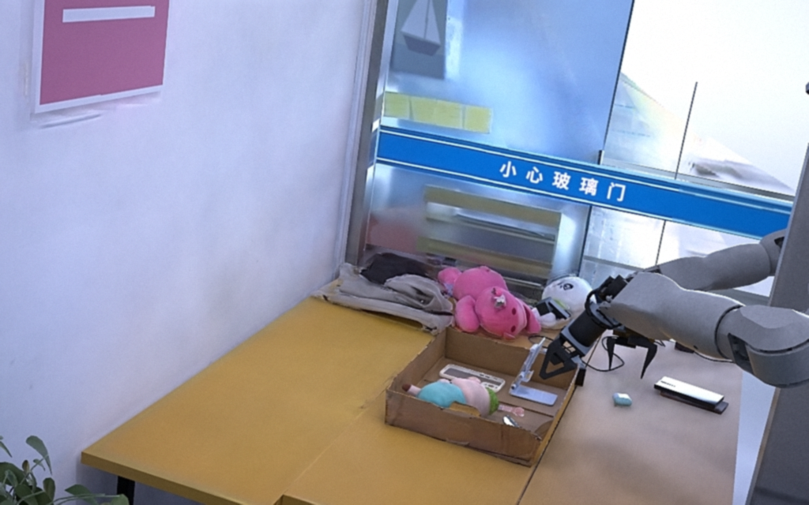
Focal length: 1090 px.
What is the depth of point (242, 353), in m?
2.626
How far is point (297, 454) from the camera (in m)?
2.176
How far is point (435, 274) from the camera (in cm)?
321.8
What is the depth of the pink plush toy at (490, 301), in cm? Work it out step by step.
Actual span ≈ 23.6 cm
Opposite edges: (452, 295), (530, 309)
Apparent span = sqrt((530 - 452)^2 + (309 - 295)^2) = 79 px
Depth = focal length * actual span / apparent span = 1090 * 23.6 / 79 = 325.6 cm
